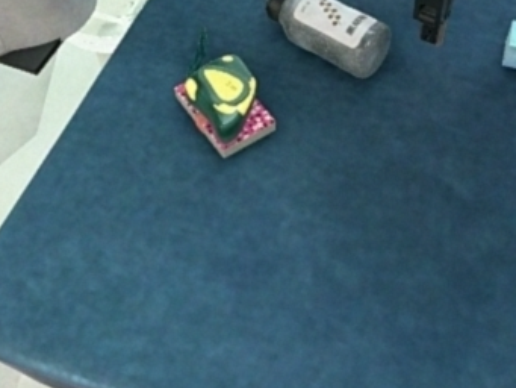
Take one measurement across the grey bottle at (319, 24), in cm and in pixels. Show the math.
Physical size ≈ 11.7 cm
Opposite edges: (281, 5), (384, 57)
Apparent size = √((384 - 281)² + (57 - 5)²) = 115 px
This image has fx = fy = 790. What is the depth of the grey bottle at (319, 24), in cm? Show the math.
Depth = focal length · physical size / apparent size = 790 · 11.7 / 115 = 80.4 cm
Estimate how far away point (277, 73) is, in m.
0.80
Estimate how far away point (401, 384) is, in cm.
62.1
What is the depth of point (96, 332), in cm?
64.4
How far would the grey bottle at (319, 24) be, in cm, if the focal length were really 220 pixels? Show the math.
Depth = focal length · physical size / apparent size = 220 · 11.7 / 115 = 22.4 cm
